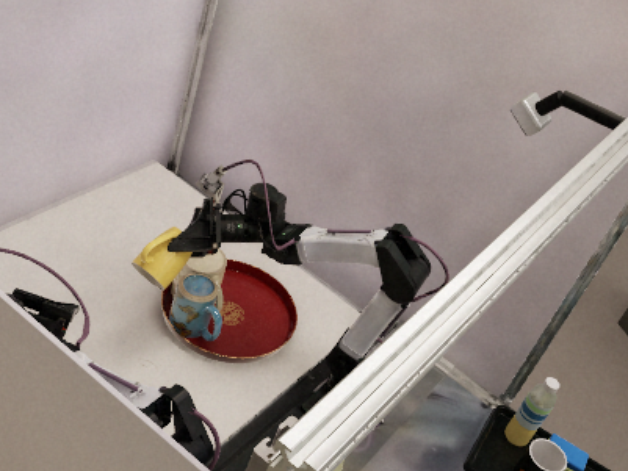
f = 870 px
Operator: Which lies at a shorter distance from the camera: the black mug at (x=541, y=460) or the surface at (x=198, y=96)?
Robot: black mug at (x=541, y=460)
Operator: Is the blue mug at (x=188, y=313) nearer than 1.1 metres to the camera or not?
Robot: no
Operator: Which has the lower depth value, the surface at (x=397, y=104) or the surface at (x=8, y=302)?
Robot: surface at (x=8, y=302)
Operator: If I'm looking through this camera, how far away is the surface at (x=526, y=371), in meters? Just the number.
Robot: 1.95
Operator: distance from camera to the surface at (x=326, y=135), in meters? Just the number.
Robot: 2.02
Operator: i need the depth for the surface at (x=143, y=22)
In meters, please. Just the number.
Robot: 1.95
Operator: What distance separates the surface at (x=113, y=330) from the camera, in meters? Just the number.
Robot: 1.83
